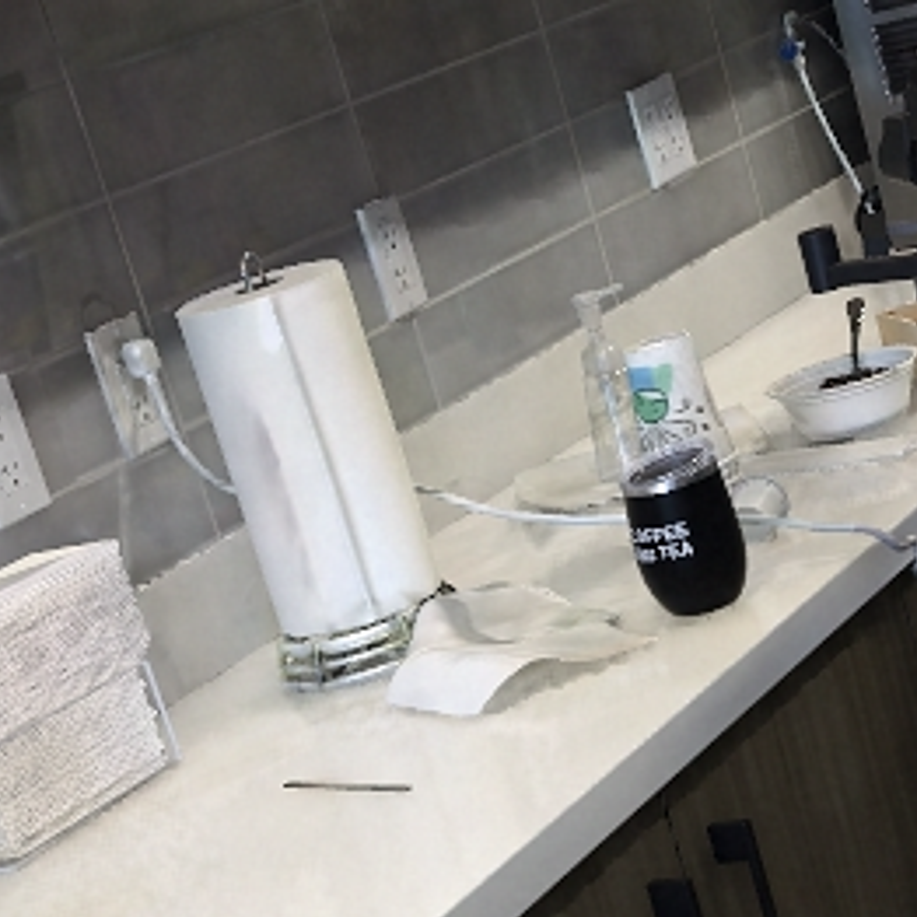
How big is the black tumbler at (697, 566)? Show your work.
Real size ≈ 11.2 cm
Edge pixels: (665, 484), (716, 612)
Size in the image = √((716 - 665)² + (612 - 484)²) = 138 px
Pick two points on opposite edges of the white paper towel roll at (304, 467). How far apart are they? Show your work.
Real size ≈ 14.0 cm
Edge pixels: (234, 488), (398, 441)
Size in the image = √((398 - 234)² + (488 - 441)²) = 171 px
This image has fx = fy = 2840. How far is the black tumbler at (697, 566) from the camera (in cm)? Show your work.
Depth = focal length · real size / size in the image = 2840 · 11.2 / 138 = 230.5 cm
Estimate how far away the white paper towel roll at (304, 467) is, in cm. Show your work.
Depth = focal length · real size / size in the image = 2840 · 14.0 / 171 = 232.5 cm
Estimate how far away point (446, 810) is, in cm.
195.9
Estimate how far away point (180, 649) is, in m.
2.48
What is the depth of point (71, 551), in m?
2.24
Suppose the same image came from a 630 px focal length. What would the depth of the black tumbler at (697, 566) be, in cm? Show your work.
Depth = focal length · real size / size in the image = 630 · 11.2 / 138 = 51.1 cm
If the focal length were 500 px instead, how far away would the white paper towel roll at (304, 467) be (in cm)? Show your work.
Depth = focal length · real size / size in the image = 500 · 14.0 / 171 = 40.9 cm
